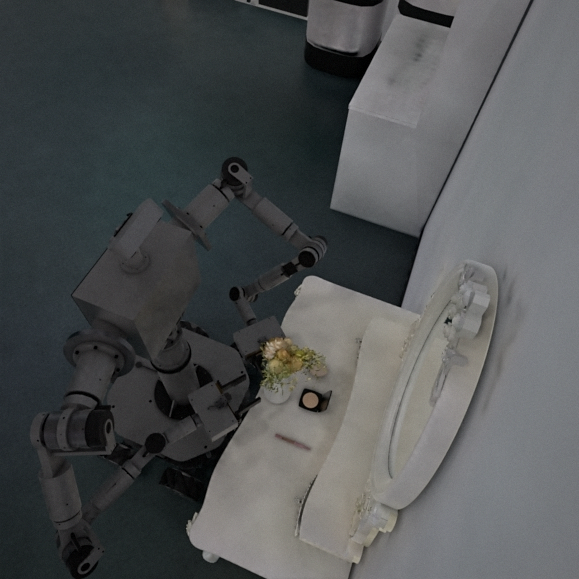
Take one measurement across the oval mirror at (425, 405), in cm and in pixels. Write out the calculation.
Real size ≈ 59.4 cm
Edge pixels: (383, 532), (474, 261)
Size in pixels = √((474 − 383)² + (532 − 261)²) = 286 px
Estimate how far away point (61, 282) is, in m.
2.586
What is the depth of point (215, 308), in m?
2.558
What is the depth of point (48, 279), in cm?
259.2
